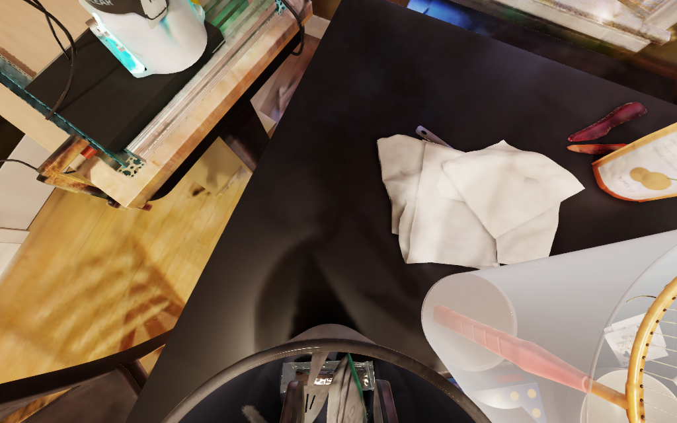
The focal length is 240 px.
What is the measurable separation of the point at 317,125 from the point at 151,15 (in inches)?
11.75

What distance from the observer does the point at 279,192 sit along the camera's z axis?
0.467 m

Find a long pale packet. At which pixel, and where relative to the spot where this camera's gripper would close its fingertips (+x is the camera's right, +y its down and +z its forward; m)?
(344, 379), offset (0.007, 0.144, 0.220)

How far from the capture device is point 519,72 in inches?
20.96

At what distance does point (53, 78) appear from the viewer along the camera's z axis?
1.468 ft

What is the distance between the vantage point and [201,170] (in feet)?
3.783

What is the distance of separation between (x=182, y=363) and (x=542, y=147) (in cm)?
78.2

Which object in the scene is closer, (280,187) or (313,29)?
(280,187)

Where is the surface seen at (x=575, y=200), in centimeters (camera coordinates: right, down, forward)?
(46.3, -2.1, 47.8)

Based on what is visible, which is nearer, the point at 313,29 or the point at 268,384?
the point at 268,384

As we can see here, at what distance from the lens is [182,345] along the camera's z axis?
0.411 metres

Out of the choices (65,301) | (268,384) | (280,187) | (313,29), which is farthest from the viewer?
(313,29)

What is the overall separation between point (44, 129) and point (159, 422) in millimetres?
596

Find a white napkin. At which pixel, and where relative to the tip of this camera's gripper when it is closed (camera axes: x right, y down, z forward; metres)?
[486,188], offset (0.267, -0.126, 0.328)

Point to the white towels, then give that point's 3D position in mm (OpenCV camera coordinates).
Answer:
(454, 223), at (215, 23, 452)

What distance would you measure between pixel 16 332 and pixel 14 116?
1.224 meters

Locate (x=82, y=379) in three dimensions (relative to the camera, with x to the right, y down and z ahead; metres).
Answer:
(-0.618, 0.407, 0.591)

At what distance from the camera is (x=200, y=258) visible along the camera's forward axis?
117.1 cm

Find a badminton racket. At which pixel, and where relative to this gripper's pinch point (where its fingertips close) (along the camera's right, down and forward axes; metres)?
(636, 358), offset (0.200, 0.014, 0.051)

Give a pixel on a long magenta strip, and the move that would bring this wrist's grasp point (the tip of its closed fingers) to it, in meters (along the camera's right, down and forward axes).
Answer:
[639,110], offset (0.629, -0.297, 0.397)

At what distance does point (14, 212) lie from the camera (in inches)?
43.36

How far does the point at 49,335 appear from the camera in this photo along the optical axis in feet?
3.580
